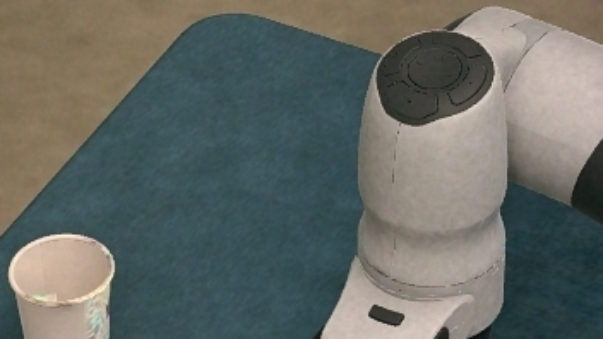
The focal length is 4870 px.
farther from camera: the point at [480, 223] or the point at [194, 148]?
the point at [194, 148]

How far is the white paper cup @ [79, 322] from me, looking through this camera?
approx. 320 cm

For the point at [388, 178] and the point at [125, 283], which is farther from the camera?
the point at [125, 283]

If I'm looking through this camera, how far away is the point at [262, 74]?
approx. 348 cm

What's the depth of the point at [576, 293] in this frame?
approx. 329 cm

